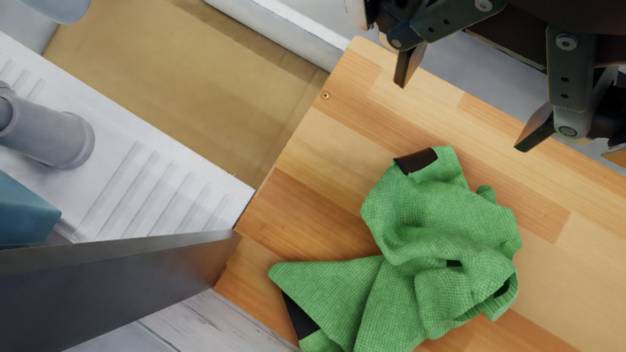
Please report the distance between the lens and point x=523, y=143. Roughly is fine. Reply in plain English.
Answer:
19 centimeters or so.
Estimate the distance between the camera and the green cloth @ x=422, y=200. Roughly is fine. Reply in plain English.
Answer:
It's about 28 centimeters away.
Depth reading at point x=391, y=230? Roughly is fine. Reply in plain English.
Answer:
27 centimeters.
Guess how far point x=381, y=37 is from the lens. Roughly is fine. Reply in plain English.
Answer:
Estimated at 18 centimeters.
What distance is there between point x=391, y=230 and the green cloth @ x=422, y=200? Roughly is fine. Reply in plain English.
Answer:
Roughly 3 centimeters.
